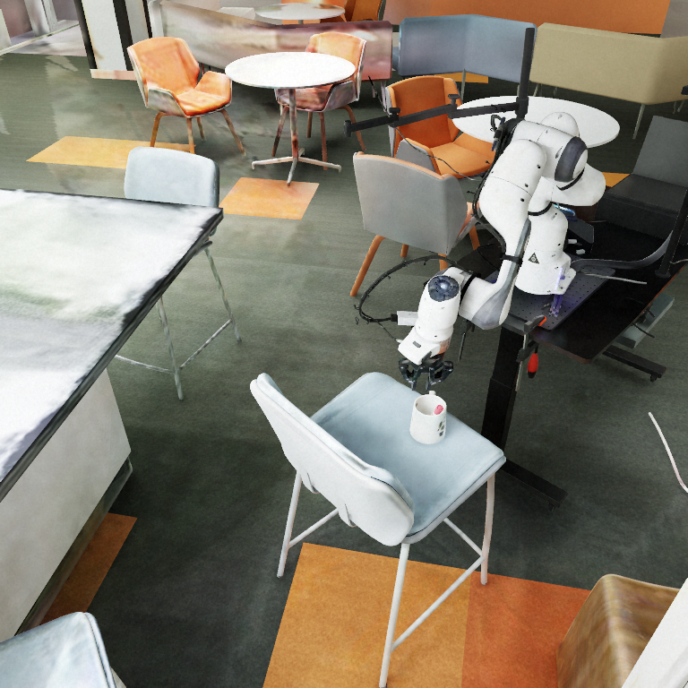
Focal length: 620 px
Estimate the distance that separates the blue grey chair at (340, 457) and the white mug at (424, 422). A rough figure will do. -> Close to 0.4 m.
Estimate the distance that separates point (453, 659) and point (412, 594). A rough figure will do. -> Close to 0.2 m.
Estimate the distance that separates point (210, 554) and point (357, 327). A rough figure will do. -> Close to 1.4 m.
Estimate the distance that separates point (494, 580) and point (500, 498). A rough figure will do. -> Close to 0.3 m.
what depth is point (500, 498) at
A rough figure will do. -> 2.3 m from the camera.
